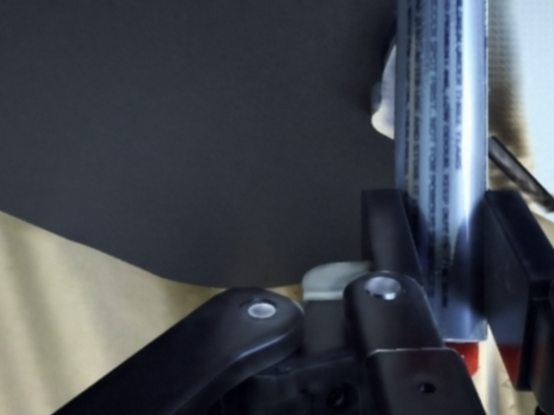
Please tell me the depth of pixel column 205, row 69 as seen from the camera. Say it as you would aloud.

Four hundred forty-two millimetres.

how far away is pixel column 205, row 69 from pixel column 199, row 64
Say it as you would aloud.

Five millimetres.

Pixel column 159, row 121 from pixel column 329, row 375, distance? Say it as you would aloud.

Three hundred seventy-four millimetres.

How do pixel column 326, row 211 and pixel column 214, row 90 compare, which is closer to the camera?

Pixel column 214, row 90.

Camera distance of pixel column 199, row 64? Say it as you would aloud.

Four hundred thirty-eight millimetres.

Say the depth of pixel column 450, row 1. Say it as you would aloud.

One hundred sixty-five millimetres.

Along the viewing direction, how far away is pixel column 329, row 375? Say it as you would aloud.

One hundred twenty-one millimetres.

